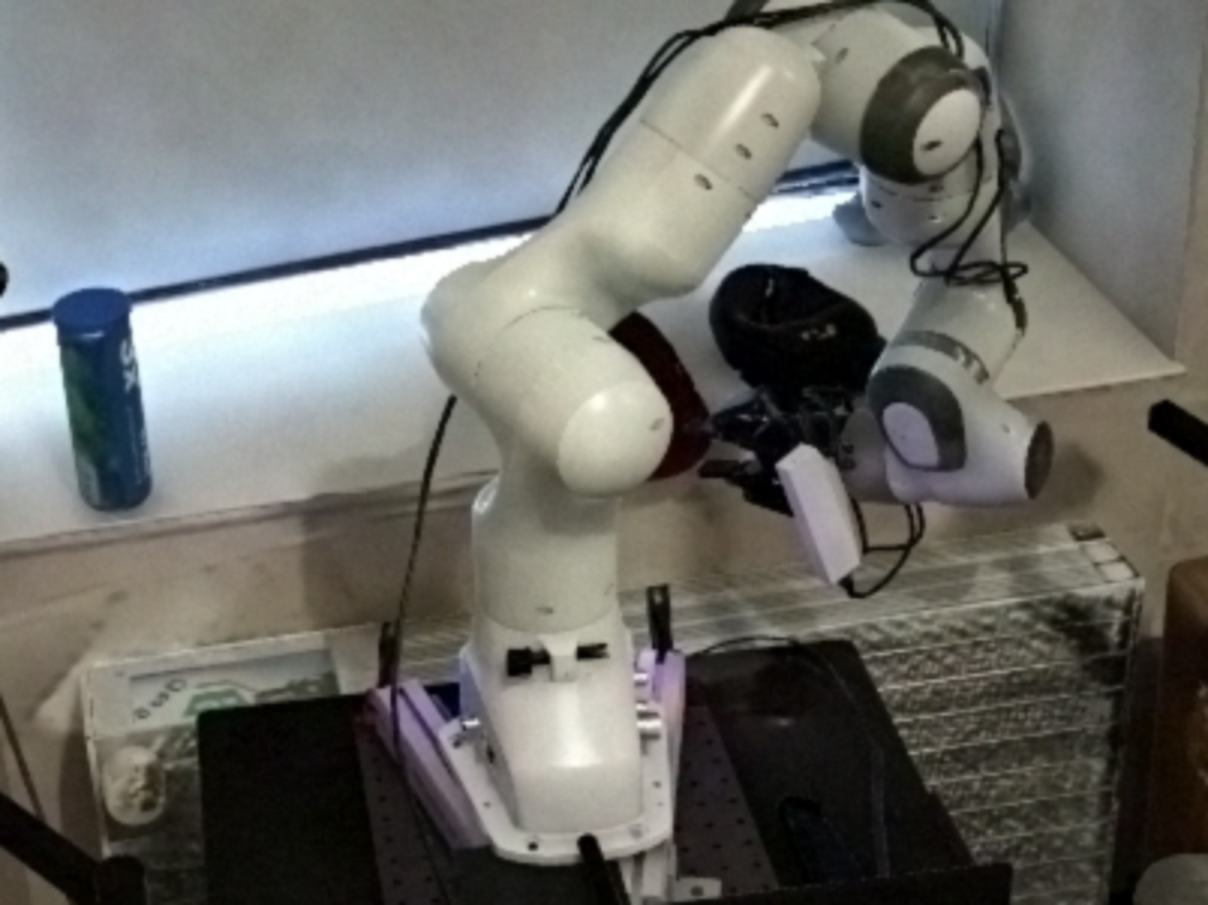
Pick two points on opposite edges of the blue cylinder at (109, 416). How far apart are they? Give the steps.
True size: about 7.2 cm
Edge pixels: (69, 422), (144, 411)
Size in pixels = sqrt((144 - 69)^2 + (422 - 411)^2) = 76 px
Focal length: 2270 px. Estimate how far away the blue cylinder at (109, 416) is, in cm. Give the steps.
Depth = focal length * true size / size in pixels = 2270 * 7.2 / 76 = 215.1 cm
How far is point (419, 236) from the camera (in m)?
2.570
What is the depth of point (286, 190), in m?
2.500
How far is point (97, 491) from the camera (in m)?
2.208
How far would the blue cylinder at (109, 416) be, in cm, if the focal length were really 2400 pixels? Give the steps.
Depth = focal length * true size / size in pixels = 2400 * 7.2 / 76 = 227.4 cm
